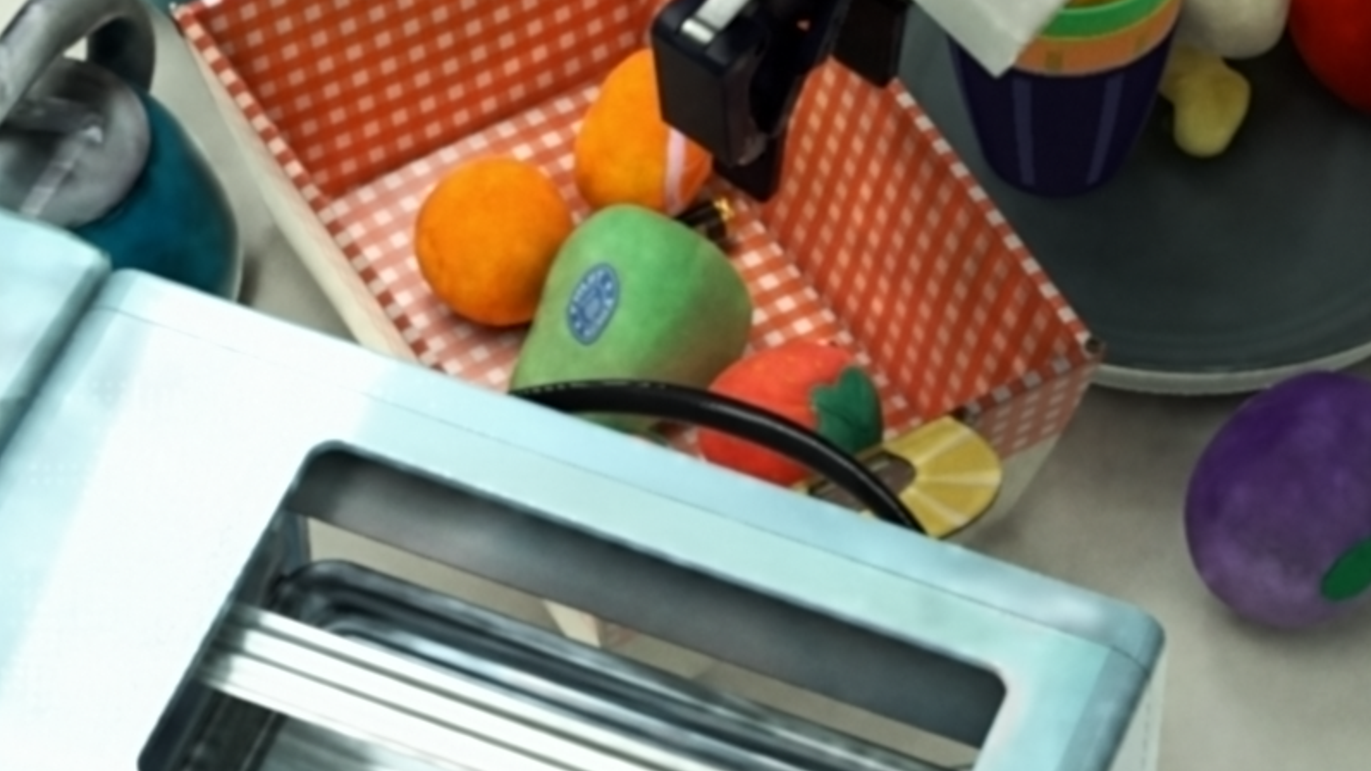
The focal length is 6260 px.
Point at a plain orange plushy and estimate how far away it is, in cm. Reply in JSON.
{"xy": [491, 224], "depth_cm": 197.4}
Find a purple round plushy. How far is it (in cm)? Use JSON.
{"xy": [1309, 530], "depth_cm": 188.6}
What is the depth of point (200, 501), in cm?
172.1
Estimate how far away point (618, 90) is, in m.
1.997
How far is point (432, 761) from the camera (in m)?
1.688
